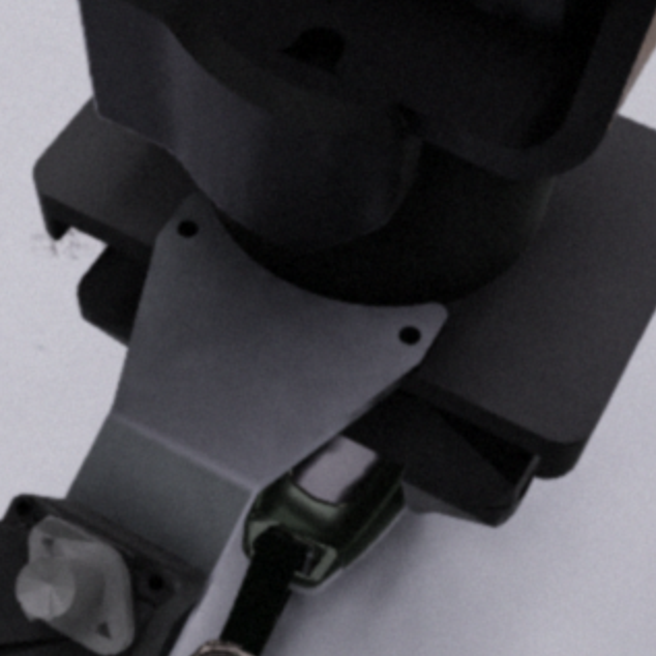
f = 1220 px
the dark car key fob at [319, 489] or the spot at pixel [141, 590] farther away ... The dark car key fob at [319, 489].
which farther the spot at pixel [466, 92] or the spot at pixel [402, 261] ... The spot at pixel [402, 261].
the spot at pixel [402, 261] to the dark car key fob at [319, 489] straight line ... 0.11 m.
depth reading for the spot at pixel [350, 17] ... 0.16 m.
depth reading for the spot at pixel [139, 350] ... 0.18 m.
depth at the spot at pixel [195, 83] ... 0.16 m.
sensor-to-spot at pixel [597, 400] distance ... 0.19 m.
